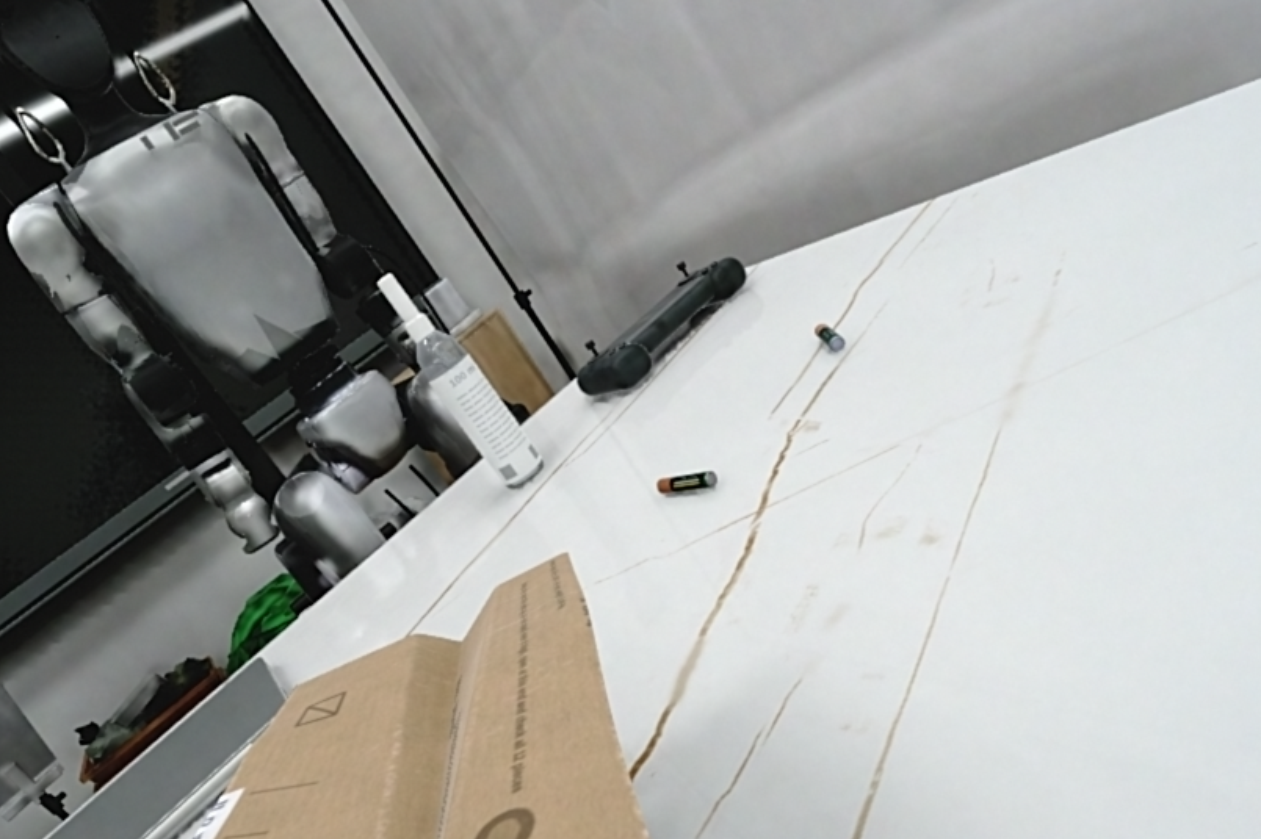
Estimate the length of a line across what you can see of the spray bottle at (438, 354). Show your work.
Physical size ≈ 21.8 cm
Endpoints: (383, 278), (530, 480)
Size in pixels = √((530 − 383)² + (480 − 278)²) = 250 px
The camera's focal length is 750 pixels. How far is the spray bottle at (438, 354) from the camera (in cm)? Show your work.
Depth = focal length × physical size / size in pixels = 750 × 21.8 / 250 = 65.4 cm
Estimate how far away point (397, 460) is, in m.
1.004
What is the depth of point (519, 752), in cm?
13.4
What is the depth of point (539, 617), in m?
0.196
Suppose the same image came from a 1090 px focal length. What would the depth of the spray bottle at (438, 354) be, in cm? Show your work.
Depth = focal length × physical size / size in pixels = 1090 × 21.8 / 250 = 95.0 cm
